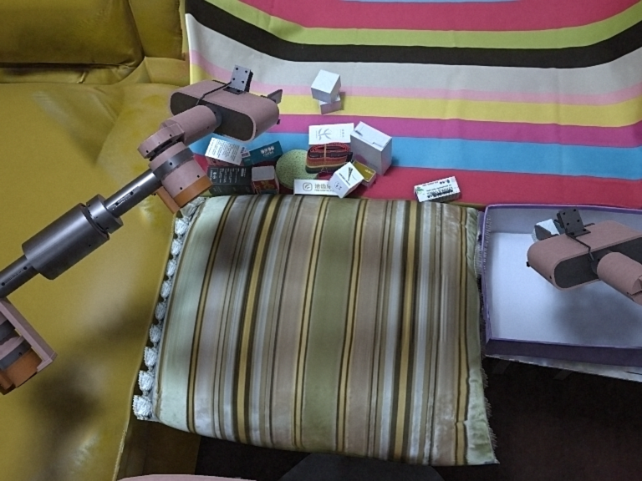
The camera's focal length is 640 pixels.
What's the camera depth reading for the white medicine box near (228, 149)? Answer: 45.5 in
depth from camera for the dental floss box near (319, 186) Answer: 44.5 in
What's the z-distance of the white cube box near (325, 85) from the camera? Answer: 45.9 in
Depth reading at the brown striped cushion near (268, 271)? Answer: 39.3 in
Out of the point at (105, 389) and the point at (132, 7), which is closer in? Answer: the point at (105, 389)
